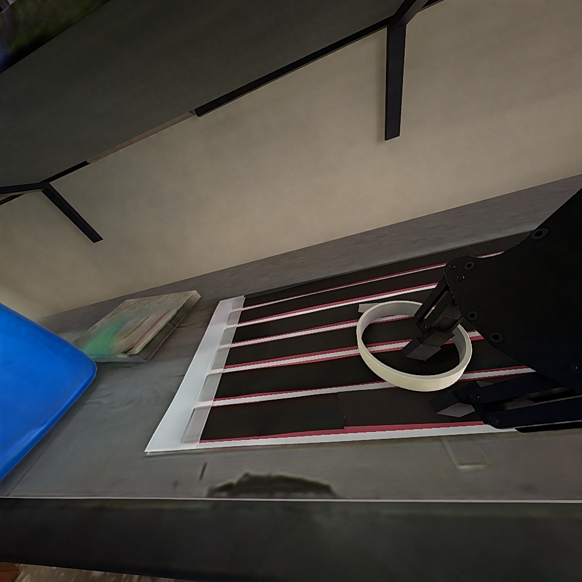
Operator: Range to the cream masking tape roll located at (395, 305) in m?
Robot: ~0.190 metres
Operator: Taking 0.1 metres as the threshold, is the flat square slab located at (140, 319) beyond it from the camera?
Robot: yes
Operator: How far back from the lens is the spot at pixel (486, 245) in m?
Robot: ~0.243 metres
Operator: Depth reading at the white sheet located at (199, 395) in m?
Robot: ~0.193 metres
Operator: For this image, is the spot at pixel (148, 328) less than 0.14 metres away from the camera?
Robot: no
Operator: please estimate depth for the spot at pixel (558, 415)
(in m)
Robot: ~0.067 metres
